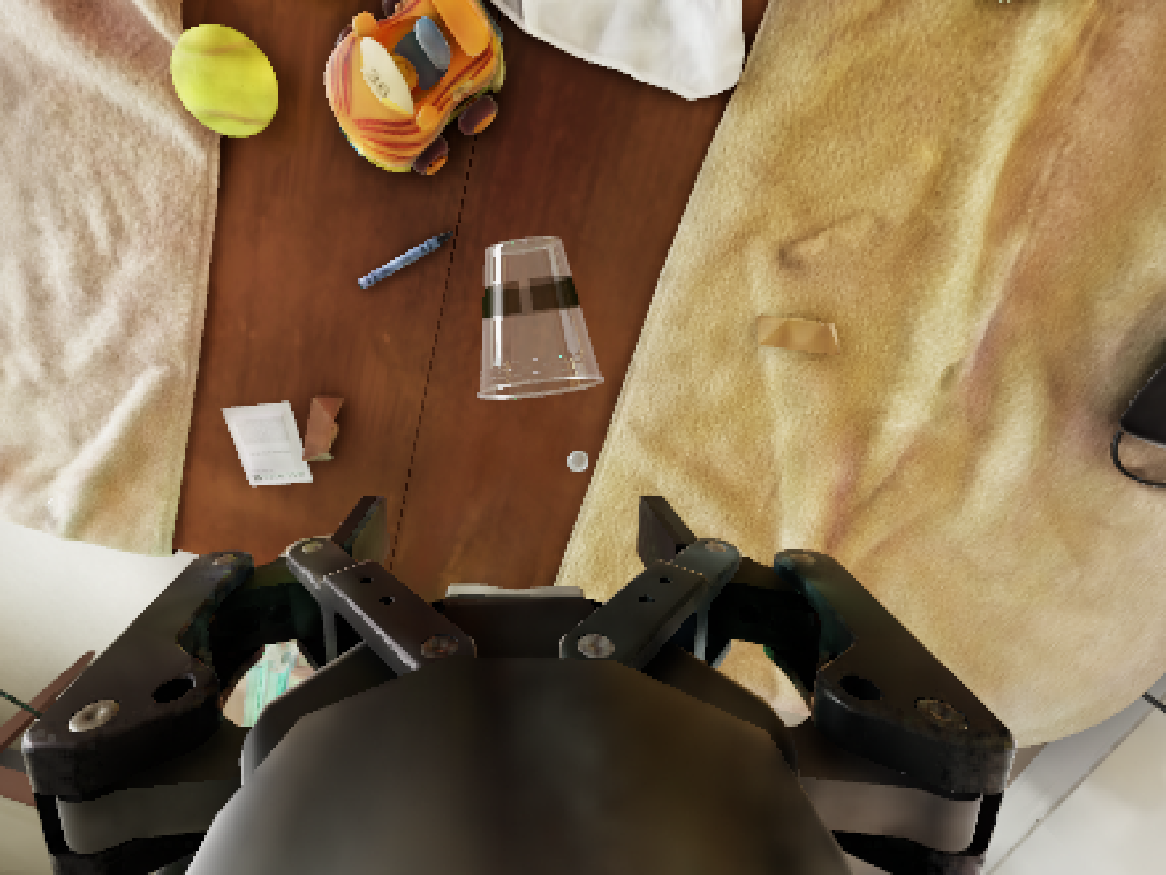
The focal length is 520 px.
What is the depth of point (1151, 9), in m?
0.33
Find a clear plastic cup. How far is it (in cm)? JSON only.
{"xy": [526, 340], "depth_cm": 35.5}
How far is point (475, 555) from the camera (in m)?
0.51
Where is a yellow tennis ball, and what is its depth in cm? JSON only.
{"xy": [221, 62], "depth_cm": 32.6}
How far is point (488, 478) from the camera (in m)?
0.48
